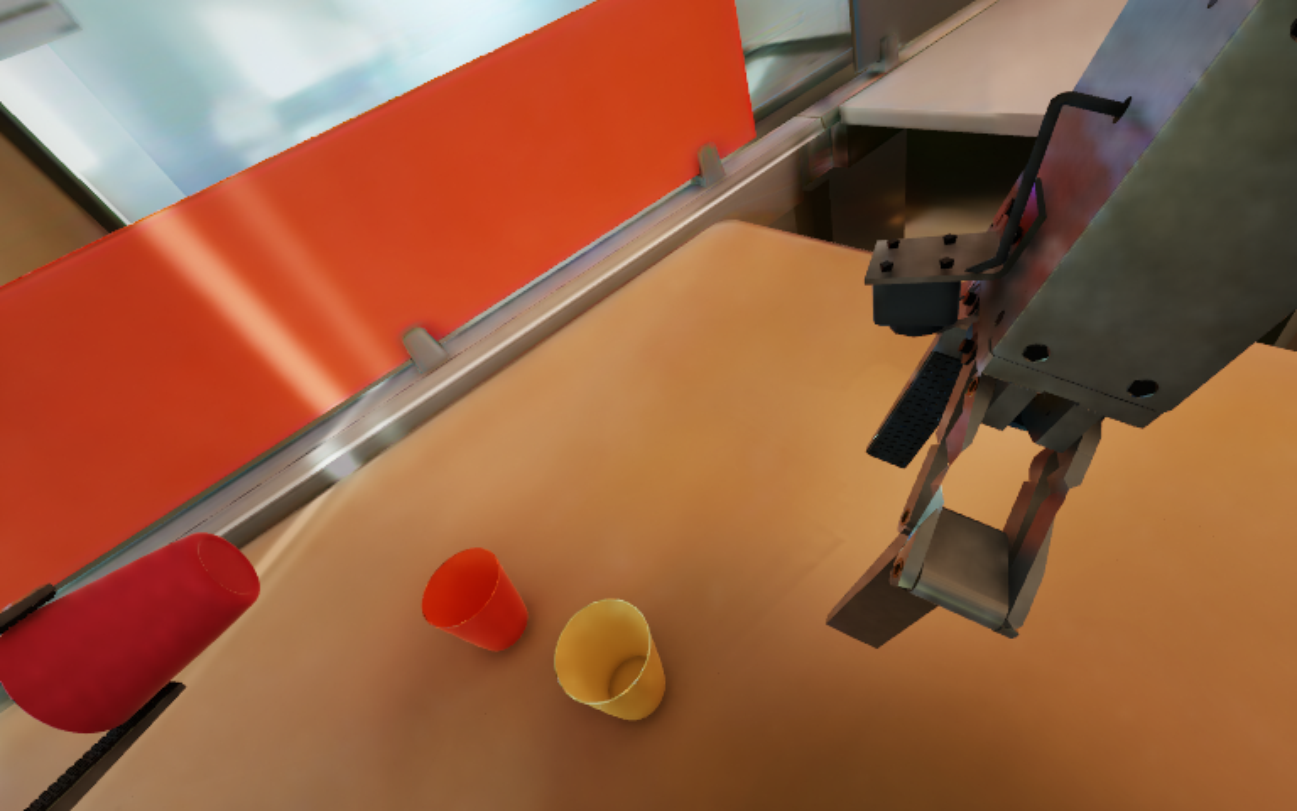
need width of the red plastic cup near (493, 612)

10.0 centimetres.

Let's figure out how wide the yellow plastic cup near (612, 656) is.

7.7 centimetres.

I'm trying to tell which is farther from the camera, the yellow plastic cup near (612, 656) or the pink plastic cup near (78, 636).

The yellow plastic cup.

